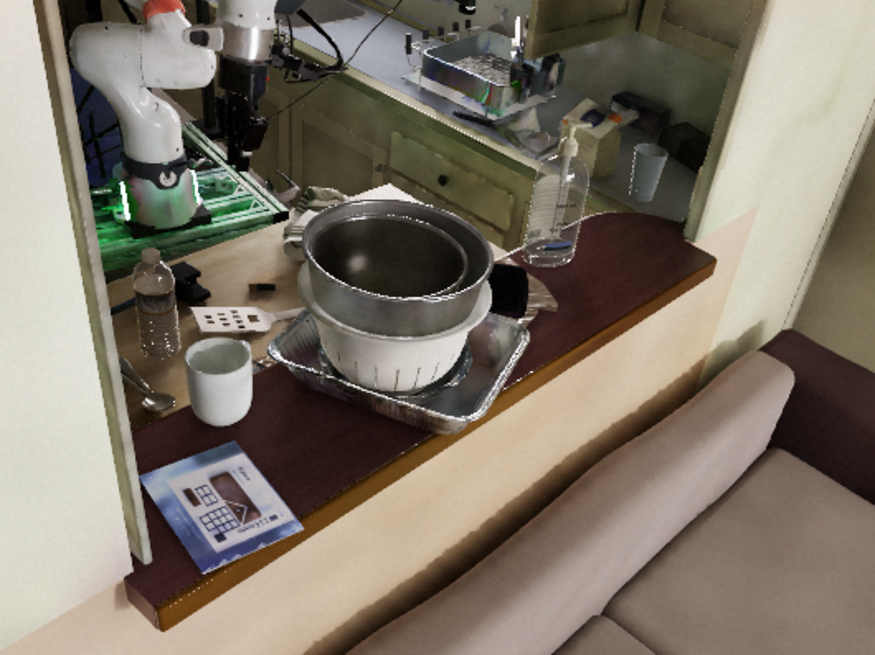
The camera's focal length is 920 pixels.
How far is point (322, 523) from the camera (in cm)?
117.0
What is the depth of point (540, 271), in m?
1.671
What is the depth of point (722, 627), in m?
1.903
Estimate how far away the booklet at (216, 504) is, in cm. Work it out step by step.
Real span ≈ 13.3 cm
Edge pixels: (175, 533), (262, 474)
Apparent span = √((262 − 175)² + (533 − 474)²) = 105 px
Distance from the camera = focal length × real span / apparent span = 920 × 13.3 / 105 = 116.5 cm
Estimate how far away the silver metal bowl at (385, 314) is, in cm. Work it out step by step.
Real span ≈ 24.0 cm
Edge pixels: (309, 268), (493, 268)
Apparent span = 493 − 309 = 184 px
Distance from the camera = focal length × real span / apparent span = 920 × 24.0 / 184 = 120.0 cm
